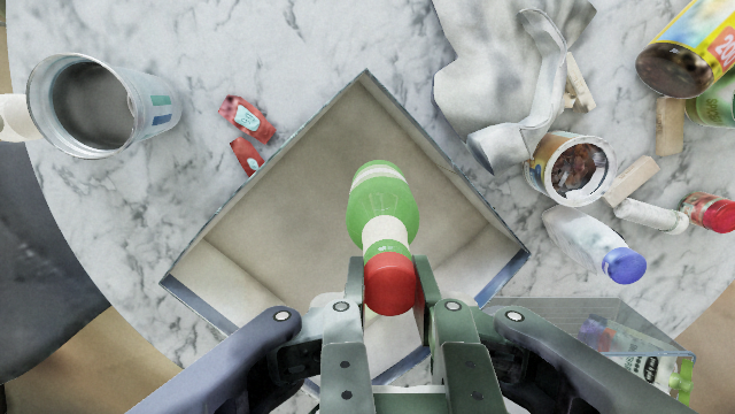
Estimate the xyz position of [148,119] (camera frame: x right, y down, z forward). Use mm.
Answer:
(-223, -89, 352)

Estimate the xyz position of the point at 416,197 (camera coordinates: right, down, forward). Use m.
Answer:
(0.067, -0.013, 0.472)

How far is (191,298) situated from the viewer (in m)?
0.38

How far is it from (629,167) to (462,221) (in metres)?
0.24

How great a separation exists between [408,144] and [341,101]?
10.1cm

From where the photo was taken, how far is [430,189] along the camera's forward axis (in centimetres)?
47.0

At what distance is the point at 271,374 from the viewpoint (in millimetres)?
110

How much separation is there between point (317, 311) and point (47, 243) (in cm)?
86.4

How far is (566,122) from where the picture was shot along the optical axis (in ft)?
1.48

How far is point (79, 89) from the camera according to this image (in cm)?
35.3

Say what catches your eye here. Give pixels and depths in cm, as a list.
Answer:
- green bottle [376, 201]: 20.7 cm
- small beige block [618, 185]: 46.6 cm
- white tube [652, 213]: 46.5 cm
- grey party cup [75, 119]: 34.9 cm

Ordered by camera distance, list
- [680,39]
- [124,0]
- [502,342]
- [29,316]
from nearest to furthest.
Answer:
[502,342]
[680,39]
[124,0]
[29,316]

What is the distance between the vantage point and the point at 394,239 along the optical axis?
0.17m

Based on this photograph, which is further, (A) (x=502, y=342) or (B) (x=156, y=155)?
(B) (x=156, y=155)

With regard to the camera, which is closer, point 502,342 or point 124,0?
point 502,342

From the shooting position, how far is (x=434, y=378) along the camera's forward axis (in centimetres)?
10.6

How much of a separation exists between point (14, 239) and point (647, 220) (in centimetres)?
106.8

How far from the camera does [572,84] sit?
1.355 ft
